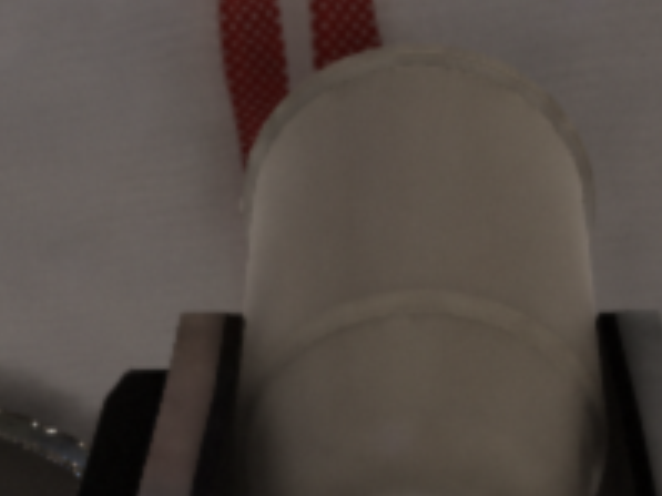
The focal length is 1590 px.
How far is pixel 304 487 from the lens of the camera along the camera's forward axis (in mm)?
143

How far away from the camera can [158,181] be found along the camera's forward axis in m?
0.256

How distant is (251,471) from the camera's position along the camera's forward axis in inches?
6.15

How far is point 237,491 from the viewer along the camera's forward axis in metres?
0.164

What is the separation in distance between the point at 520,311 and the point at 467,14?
0.096 metres

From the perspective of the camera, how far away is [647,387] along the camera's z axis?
0.509ft

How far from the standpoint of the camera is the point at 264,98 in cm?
24.9

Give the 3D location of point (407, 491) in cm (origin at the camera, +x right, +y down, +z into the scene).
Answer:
(0.7, 2.1, 13.9)

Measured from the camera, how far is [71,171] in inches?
10.11

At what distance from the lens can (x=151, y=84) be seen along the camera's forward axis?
0.810 feet

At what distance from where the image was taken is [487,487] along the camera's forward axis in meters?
0.139

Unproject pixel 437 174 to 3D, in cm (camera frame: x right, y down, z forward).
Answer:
(1.1, -0.8, 17.1)

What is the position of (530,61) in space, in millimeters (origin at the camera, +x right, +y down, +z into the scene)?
(31, -29, 244)
